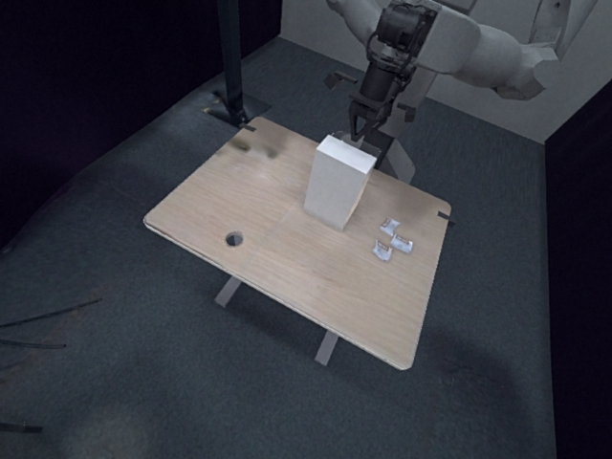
Operator: Is the surface at [23, 298] more remote from the camera than the white organizer near [330, 200]? True or false?
Robot: True.
Operator: Let me know the depth of the surface at [32, 243]. Reply in plain English.
Robot: About 4.6 feet from the camera.
Operator: Report the depth value at the surface at [559, 383]. Reply in plain English.
Robot: I'd estimate 4.1 feet.
Operator: I'd like the distance from the camera to the surface at [545, 251]. Reply in plain English.
Robot: About 6.1 feet from the camera.
